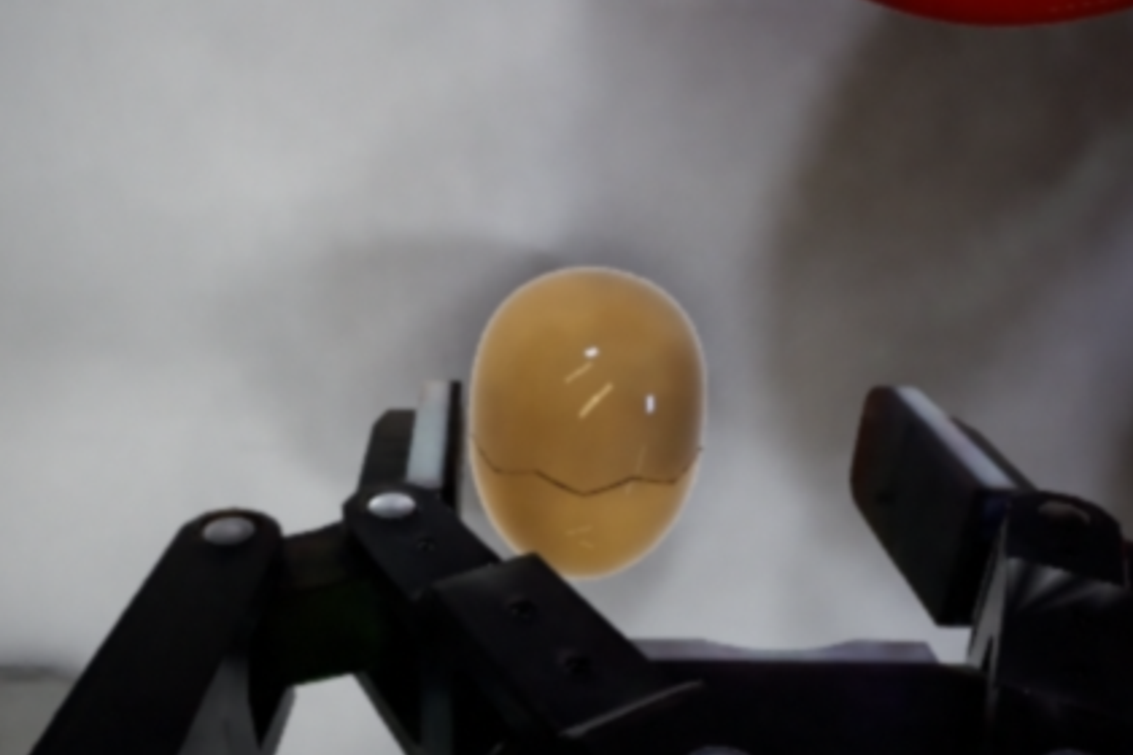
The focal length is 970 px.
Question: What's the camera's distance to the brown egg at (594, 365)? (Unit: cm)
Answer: 16.1 cm

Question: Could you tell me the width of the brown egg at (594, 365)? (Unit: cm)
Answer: 4.2 cm

